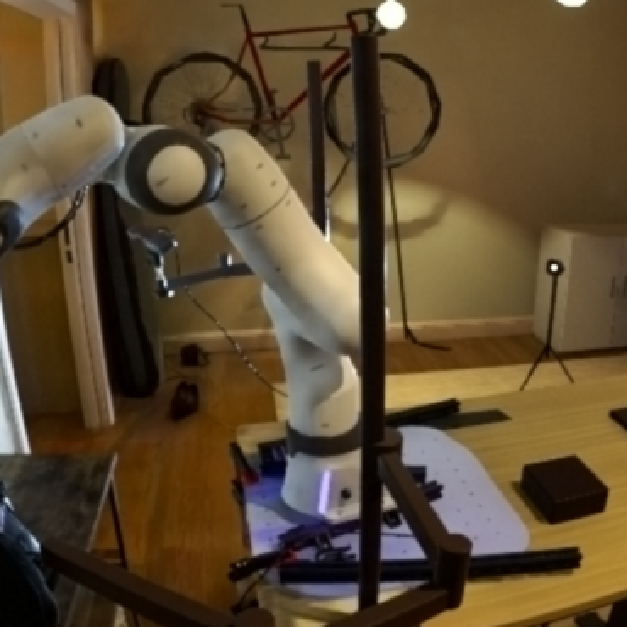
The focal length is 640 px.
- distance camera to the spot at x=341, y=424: 97.5 cm.
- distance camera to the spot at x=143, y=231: 128.6 cm.
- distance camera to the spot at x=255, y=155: 79.9 cm.
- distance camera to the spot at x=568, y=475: 104.3 cm.
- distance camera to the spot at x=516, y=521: 99.9 cm.
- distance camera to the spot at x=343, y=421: 97.5 cm.
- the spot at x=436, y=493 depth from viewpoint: 107.8 cm.
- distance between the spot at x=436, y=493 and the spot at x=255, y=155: 65.5 cm.
